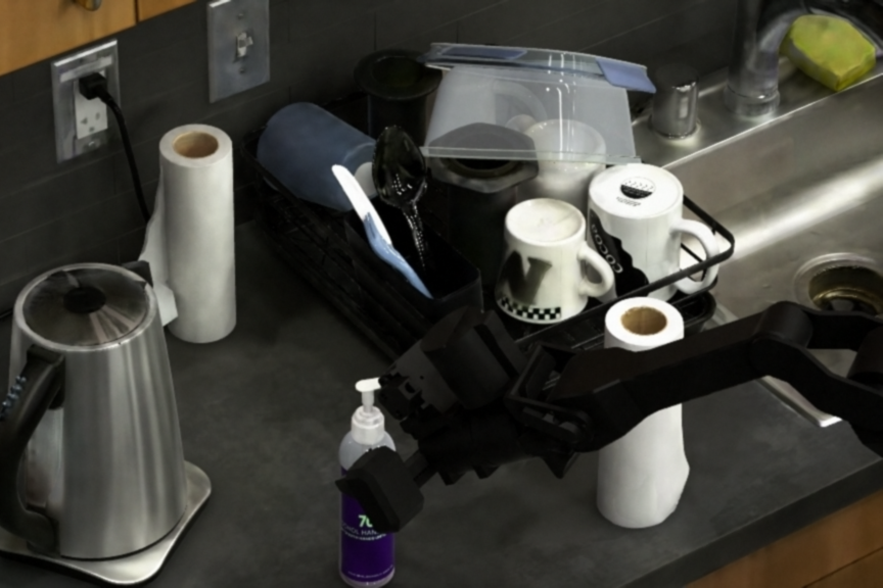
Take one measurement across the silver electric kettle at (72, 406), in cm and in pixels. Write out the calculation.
True size ~ 25.4 cm
Opposite edges: (54, 268), (93, 561)
Apparent size = sqrt((93 - 54)**2 + (561 - 268)**2) = 296 px
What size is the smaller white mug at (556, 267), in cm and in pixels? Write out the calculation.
True size ~ 11.2 cm
Opposite edges: (549, 323), (566, 202)
Apparent size = sqrt((566 - 549)**2 + (323 - 202)**2) = 122 px
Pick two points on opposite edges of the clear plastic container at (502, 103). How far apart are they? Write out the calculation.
True size ~ 18.4 cm
Opposite edges: (432, 111), (630, 120)
Apparent size = sqrt((630 - 432)**2 + (120 - 111)**2) = 198 px
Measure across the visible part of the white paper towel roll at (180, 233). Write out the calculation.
True size ~ 8.4 cm
Opposite edges: (145, 234), (233, 232)
Apparent size = sqrt((233 - 145)**2 + (234 - 232)**2) = 88 px
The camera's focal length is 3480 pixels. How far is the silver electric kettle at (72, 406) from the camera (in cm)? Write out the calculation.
Depth = focal length * true size / apparent size = 3480 * 25.4 / 296 = 298.6 cm
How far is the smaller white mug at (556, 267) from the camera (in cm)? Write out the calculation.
Depth = focal length * true size / apparent size = 3480 * 11.2 / 122 = 319.5 cm
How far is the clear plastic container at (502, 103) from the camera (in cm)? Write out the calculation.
Depth = focal length * true size / apparent size = 3480 * 18.4 / 198 = 323.4 cm
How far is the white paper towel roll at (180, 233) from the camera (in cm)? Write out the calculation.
Depth = focal length * true size / apparent size = 3480 * 8.4 / 88 = 332.2 cm
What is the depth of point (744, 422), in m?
3.137
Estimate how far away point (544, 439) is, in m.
2.728
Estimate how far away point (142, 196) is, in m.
3.191
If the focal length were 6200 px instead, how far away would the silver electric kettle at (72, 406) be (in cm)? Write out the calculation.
Depth = focal length * true size / apparent size = 6200 * 25.4 / 296 = 532.0 cm
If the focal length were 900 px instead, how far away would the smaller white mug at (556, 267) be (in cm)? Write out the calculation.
Depth = focal length * true size / apparent size = 900 * 11.2 / 122 = 82.6 cm
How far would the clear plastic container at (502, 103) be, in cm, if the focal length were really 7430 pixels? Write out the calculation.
Depth = focal length * true size / apparent size = 7430 * 18.4 / 198 = 690.5 cm
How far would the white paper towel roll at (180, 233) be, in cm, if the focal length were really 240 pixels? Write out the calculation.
Depth = focal length * true size / apparent size = 240 * 8.4 / 88 = 22.9 cm
